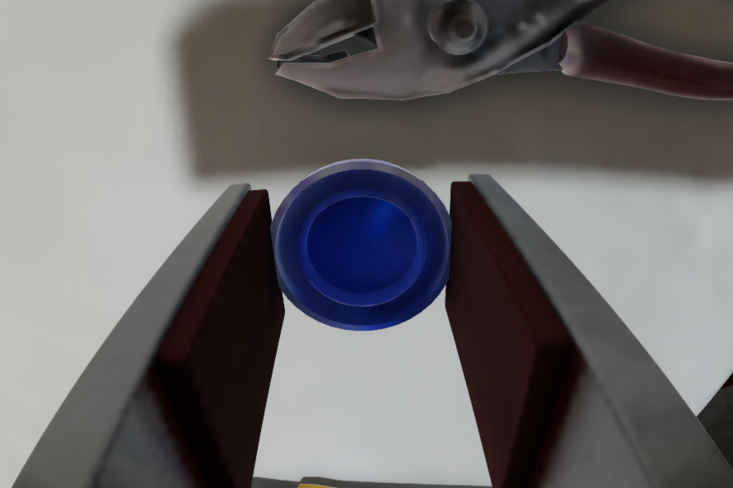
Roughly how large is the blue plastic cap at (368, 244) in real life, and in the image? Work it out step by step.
Actual size ≈ 2.9 cm
Edges: (272, 244), (450, 244)
Size in the image = 450 - 272 = 178 px
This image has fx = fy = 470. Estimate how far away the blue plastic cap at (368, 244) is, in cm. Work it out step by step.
Depth = focal length × actual size / size in the image = 470 × 2.9 / 178 = 7.7 cm
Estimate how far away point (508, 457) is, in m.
0.04
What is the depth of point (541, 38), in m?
0.11
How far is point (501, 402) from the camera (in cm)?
4.8
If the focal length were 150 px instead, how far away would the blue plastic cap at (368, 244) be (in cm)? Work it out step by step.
Depth = focal length × actual size / size in the image = 150 × 2.9 / 178 = 2.4 cm
